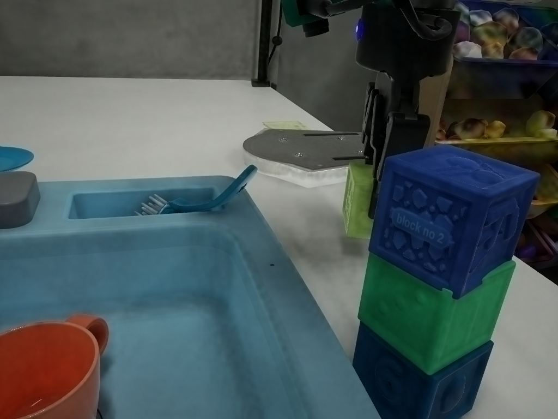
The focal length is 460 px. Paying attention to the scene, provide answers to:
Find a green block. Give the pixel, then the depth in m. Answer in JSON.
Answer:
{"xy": [416, 312], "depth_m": 0.233}

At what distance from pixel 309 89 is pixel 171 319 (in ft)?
3.675

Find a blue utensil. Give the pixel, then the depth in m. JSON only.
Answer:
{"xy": [243, 178], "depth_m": 0.274}

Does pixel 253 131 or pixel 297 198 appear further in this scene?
pixel 253 131

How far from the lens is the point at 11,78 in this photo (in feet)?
3.379

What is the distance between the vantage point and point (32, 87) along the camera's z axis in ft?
3.196

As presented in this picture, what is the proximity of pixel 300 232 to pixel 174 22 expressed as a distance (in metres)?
0.839

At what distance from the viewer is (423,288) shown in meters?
0.226

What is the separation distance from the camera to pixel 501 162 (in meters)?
0.233

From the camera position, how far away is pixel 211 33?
1.150 meters

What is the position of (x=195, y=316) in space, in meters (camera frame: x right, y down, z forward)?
(-0.051, 0.066, 0.285)

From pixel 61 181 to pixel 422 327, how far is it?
0.809 feet

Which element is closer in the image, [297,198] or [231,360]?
[231,360]

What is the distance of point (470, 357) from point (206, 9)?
1078 mm

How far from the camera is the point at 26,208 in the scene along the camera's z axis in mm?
256

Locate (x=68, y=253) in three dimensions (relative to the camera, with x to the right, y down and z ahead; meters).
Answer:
(-0.118, 0.025, 0.258)

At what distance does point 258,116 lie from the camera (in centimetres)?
89.4

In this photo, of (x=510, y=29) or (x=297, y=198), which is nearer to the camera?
(x=297, y=198)

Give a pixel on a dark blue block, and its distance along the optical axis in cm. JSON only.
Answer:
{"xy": [443, 202], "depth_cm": 20.6}

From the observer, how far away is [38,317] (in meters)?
0.267
